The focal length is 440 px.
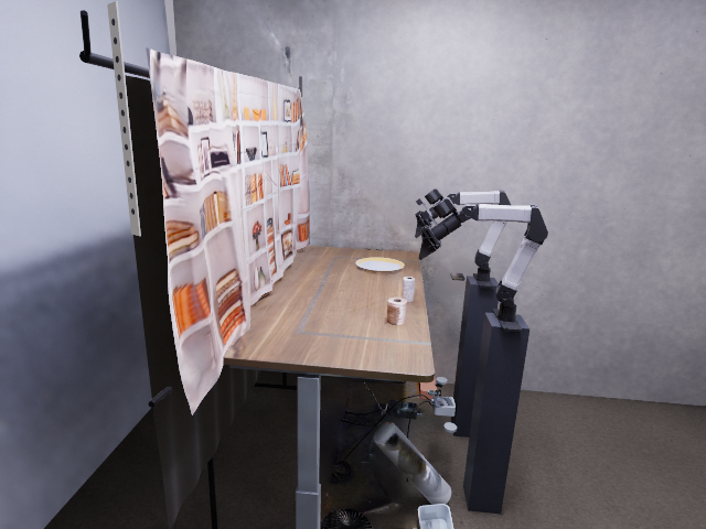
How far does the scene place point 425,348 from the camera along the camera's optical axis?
1465 millimetres

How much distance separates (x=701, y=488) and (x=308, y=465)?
1.930 m

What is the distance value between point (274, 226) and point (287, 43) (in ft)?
3.917

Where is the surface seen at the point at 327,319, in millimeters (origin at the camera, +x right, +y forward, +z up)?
(-98, 1677, -207)

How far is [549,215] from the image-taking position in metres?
2.558

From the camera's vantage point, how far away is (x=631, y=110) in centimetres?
236.9

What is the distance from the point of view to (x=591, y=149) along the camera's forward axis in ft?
8.011

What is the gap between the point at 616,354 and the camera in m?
2.715

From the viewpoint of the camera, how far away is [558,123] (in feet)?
7.974

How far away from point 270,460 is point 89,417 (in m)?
0.852

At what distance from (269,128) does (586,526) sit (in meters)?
2.128

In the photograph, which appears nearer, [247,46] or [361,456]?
[361,456]

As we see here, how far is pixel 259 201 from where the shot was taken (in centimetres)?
175.4

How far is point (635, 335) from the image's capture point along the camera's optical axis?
267.1cm

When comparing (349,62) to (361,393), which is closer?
(349,62)

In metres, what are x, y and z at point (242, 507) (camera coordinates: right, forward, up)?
(-0.473, 1.886, -1.038)

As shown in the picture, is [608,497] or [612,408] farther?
[612,408]

